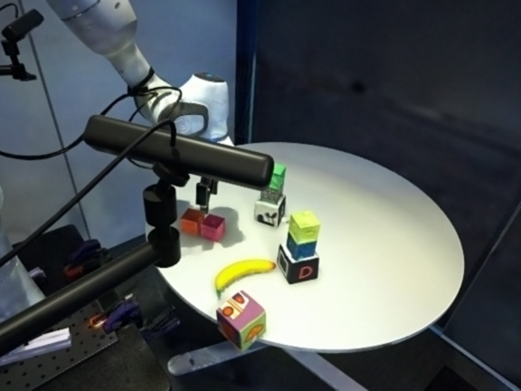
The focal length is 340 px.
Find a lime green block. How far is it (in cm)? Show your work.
Pixel: (298, 222)
Edge pixels: (301, 211), (306, 242)
Apparent span = √((306 - 301)² + (242 - 211)²) = 31 px
Actual span ≈ 7.5 cm
Distance = focal length × actual span / apparent span = 340 × 7.5 / 31 = 82.3 cm
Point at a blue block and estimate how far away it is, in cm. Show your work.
Pixel: (305, 248)
Edge pixels: (285, 244), (314, 252)
Apparent span = √((314 - 285)² + (252 - 244)²) = 30 px
Actual span ≈ 7.5 cm
Distance = focal length × actual span / apparent span = 340 × 7.5 / 30 = 85.0 cm
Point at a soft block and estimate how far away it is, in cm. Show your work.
Pixel: (241, 318)
Edge pixels: (226, 301), (258, 338)
Apparent span = √((258 - 226)² + (338 - 301)²) = 49 px
Actual span ≈ 10.8 cm
Distance = focal length × actual span / apparent span = 340 × 10.8 / 49 = 74.9 cm
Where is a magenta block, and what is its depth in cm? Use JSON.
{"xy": [216, 228], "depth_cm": 97.4}
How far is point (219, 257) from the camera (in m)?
0.96
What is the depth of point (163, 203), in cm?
31.0
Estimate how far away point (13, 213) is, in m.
1.54
